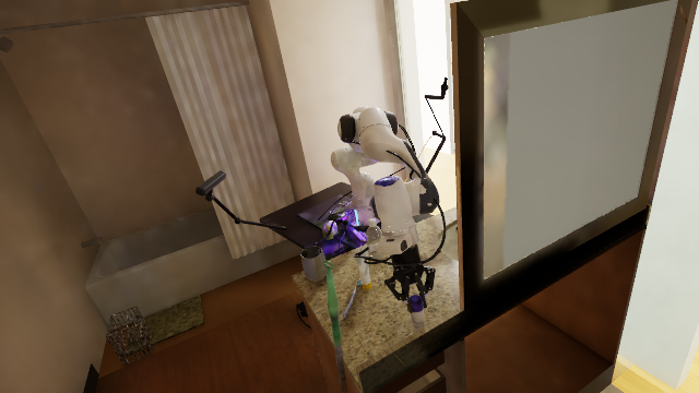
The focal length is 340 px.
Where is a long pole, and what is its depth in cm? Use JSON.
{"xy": [332, 314], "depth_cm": 74.2}
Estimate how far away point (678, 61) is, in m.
1.027
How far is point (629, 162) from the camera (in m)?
1.054
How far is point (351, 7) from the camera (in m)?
2.110
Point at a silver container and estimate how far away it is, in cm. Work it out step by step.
Position in the image: (310, 263)
Edges: (310, 246), (318, 280)
Size in pixels = sqrt((318 - 310)^2 + (280 - 246)^2) = 35 px
True size: about 12.5 cm
Depth = focal length * true size / size in pixels = 340 * 12.5 / 35 = 121.4 cm
